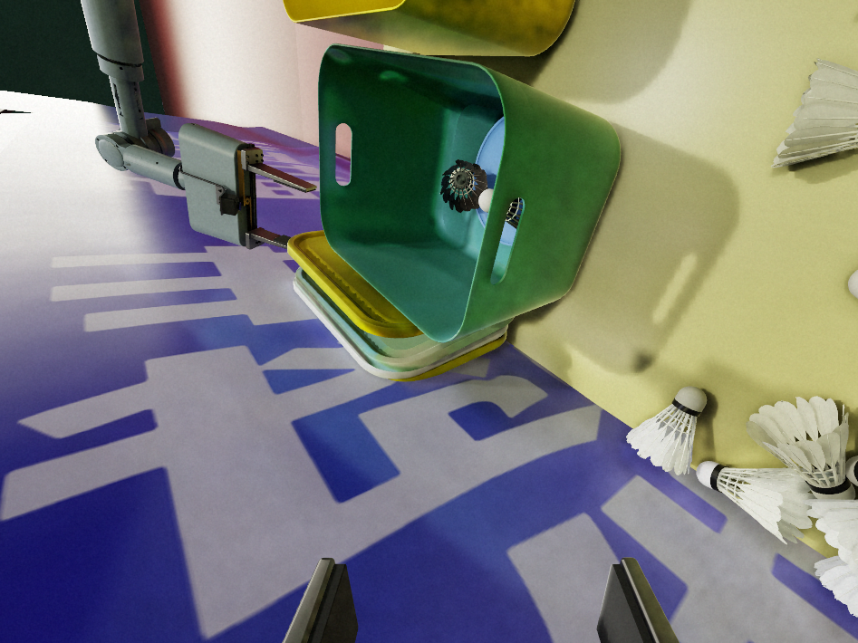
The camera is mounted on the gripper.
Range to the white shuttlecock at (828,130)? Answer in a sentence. In this image, the depth of the white shuttlecock at (828,130) is roughly 9.2 inches.
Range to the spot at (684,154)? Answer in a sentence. In this image, the depth of the spot at (684,154) is roughly 13.2 inches.
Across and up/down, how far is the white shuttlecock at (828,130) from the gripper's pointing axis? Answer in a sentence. It's 9.1 inches right and 5.4 inches up in the gripper's frame.
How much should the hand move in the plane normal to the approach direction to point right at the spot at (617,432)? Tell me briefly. Move 7.0 inches right and 6.4 inches down.
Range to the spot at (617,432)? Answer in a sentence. In this image, the depth of the spot at (617,432) is roughly 17.0 inches.
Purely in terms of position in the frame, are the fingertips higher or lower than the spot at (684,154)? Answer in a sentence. The fingertips are lower in the frame.
